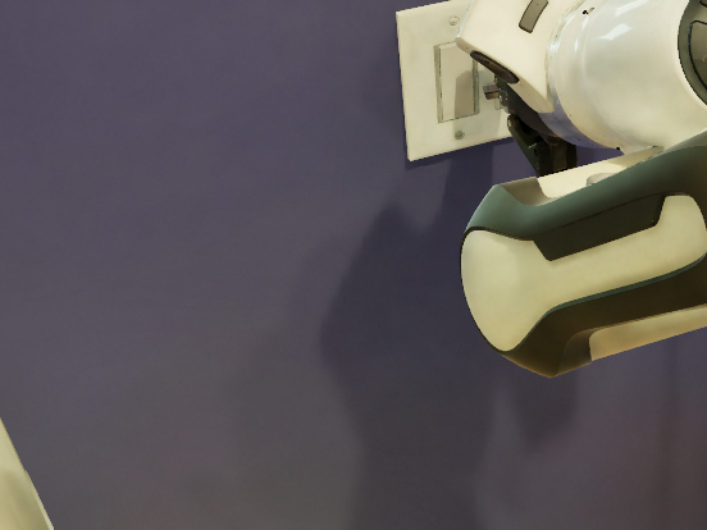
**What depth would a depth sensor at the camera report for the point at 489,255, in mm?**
Around 556 mm

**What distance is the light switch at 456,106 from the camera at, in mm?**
Around 876 mm

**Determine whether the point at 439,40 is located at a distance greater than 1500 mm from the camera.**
Nope

